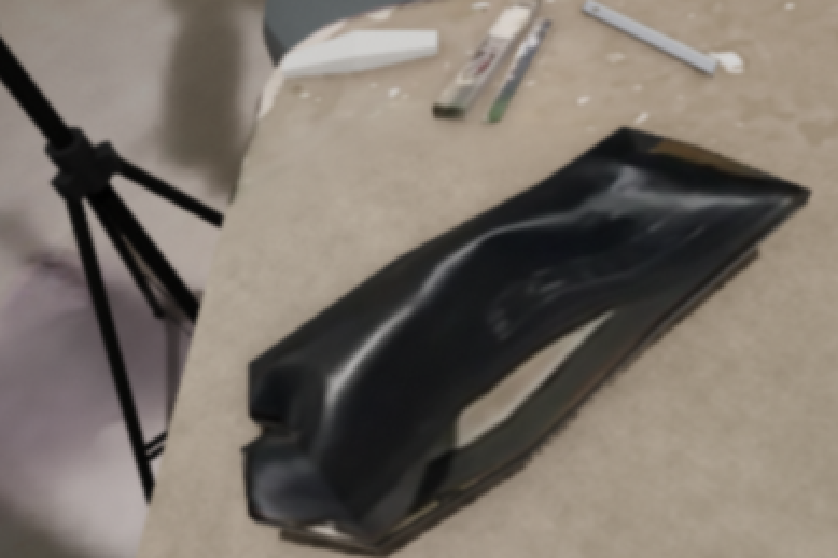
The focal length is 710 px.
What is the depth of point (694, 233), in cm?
25.0
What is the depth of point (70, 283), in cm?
119.3
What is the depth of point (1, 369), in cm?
112.1
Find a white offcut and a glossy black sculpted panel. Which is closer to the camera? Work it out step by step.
White offcut: pixel (334, 54), depth ≈ 40.0 cm
Glossy black sculpted panel: pixel (416, 421), depth ≈ 24.5 cm
Depths: 24.5 < 40.0
Answer: glossy black sculpted panel
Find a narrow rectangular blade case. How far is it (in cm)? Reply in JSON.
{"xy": [498, 52], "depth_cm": 36.9}
